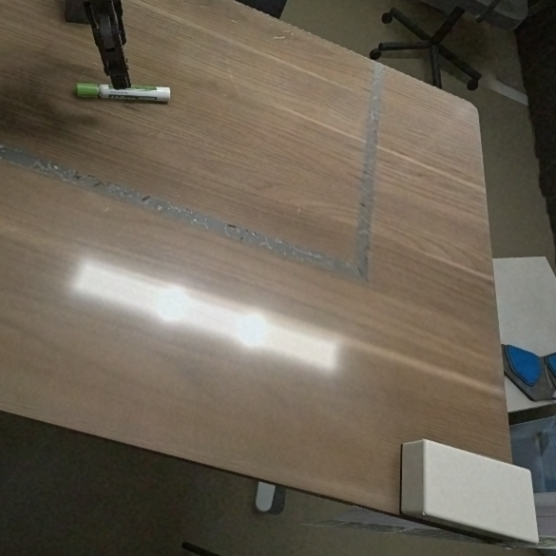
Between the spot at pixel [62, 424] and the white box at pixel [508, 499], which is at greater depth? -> Of the spot at pixel [62, 424] and the white box at pixel [508, 499], the one farther from the camera is the white box at pixel [508, 499].
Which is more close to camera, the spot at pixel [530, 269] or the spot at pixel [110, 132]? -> The nearer to the camera, of the spot at pixel [530, 269] and the spot at pixel [110, 132], is the spot at pixel [110, 132].
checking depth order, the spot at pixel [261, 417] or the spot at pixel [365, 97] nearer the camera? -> Looking at the spot at pixel [261, 417] and the spot at pixel [365, 97], the camera sits closer to the spot at pixel [261, 417].
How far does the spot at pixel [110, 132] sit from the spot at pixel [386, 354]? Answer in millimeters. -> A straight line from the spot at pixel [386, 354] to the spot at pixel [110, 132] would be 448 millimetres long.
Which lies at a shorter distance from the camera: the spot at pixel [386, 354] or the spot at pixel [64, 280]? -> Out of the spot at pixel [386, 354] and the spot at pixel [64, 280], closest to the camera is the spot at pixel [64, 280].
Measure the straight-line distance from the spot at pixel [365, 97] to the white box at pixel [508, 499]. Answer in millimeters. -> The vector from the spot at pixel [365, 97] to the white box at pixel [508, 499] has a length of 612 millimetres.
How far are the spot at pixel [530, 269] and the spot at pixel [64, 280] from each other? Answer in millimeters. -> The straight-line distance between the spot at pixel [530, 269] and the spot at pixel [64, 280] is 1573 millimetres.
